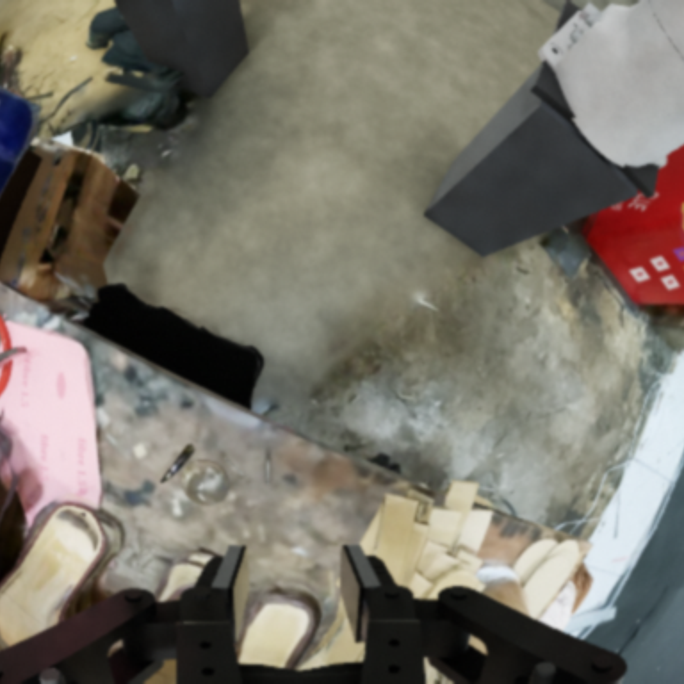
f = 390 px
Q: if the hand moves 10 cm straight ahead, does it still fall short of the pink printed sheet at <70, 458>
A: yes
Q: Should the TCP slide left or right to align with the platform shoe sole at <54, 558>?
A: left
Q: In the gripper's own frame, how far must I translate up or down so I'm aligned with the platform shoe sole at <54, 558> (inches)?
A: down 2.8 in
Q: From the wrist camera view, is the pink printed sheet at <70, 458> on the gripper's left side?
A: yes
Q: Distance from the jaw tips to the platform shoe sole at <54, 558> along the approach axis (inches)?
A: about 4.5 in
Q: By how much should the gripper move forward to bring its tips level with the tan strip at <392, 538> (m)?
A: about 0.112 m
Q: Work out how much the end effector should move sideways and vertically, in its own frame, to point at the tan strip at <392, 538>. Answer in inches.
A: right 2.7 in, down 1.4 in
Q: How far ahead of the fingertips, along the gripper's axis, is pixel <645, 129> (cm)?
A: about 4.5 cm
